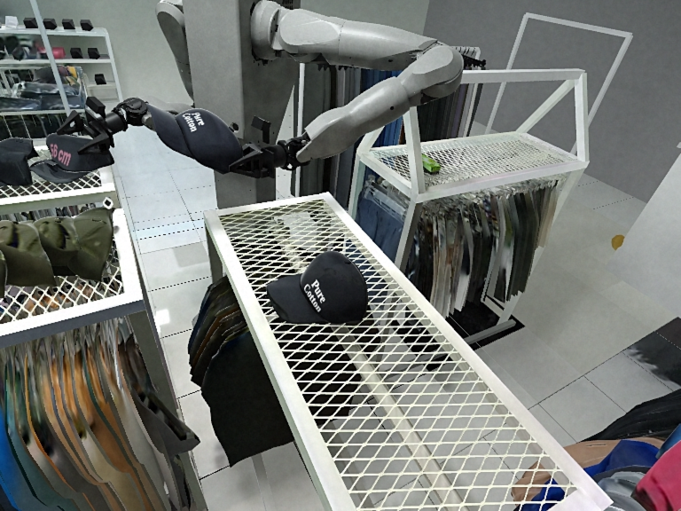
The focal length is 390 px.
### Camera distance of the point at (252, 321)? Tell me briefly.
About 79.5 cm from the camera.

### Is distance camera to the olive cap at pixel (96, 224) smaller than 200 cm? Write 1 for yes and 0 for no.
1

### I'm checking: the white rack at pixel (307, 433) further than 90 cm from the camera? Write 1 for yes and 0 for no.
0

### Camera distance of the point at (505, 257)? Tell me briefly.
I'd estimate 171.3 cm.

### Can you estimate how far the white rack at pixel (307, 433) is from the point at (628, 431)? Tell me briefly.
Straight line: 113.8 cm.

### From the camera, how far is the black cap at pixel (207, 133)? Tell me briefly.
Close to 89.2 cm.

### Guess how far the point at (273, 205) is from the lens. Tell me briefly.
About 116.5 cm from the camera.

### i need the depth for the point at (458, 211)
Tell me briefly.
The depth is 152.6 cm.

